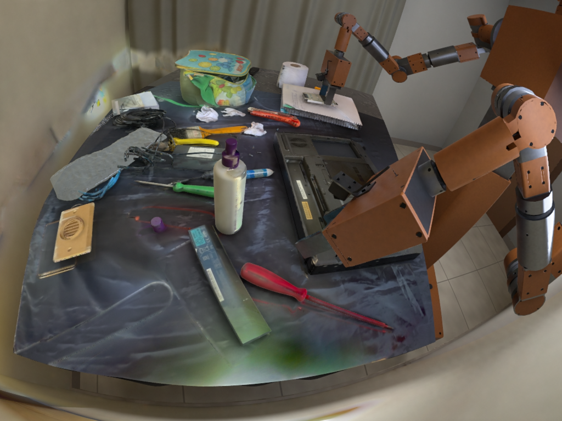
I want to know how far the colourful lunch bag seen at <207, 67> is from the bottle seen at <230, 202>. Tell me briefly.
Looks like 0.522 m.
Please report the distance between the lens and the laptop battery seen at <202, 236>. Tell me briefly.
Estimated at 0.373 m.
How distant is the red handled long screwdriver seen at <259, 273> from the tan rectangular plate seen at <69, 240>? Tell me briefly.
About 0.332 m, straight-line.
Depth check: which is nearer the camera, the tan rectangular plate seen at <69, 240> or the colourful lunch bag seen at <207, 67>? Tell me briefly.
Should be the tan rectangular plate.
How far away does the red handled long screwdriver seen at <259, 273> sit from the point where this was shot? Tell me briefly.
That's 0.342 m.
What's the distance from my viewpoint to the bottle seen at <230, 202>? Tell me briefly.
The camera is 0.348 m from the bottle seen at <230, 202>.
